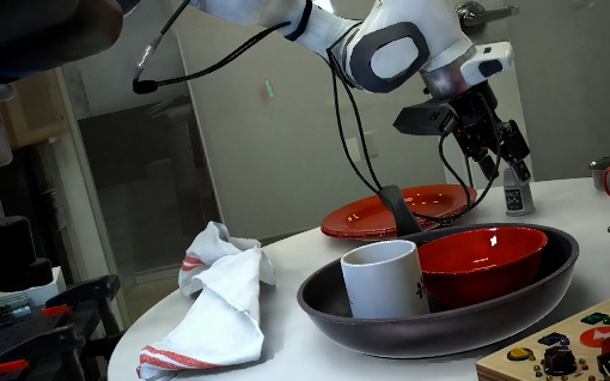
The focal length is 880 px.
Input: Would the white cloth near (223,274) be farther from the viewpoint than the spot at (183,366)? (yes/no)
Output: Yes
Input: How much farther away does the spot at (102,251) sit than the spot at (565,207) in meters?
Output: The spot at (102,251) is 1.23 m farther back.
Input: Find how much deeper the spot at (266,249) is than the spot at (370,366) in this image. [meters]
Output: Depth difference is 0.58 m.
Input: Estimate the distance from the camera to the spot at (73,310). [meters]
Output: Looks like 1.27 m.
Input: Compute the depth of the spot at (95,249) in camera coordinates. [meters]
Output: Looks like 2.54 m.
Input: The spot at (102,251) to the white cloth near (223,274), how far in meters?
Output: Straight line: 1.50 m.
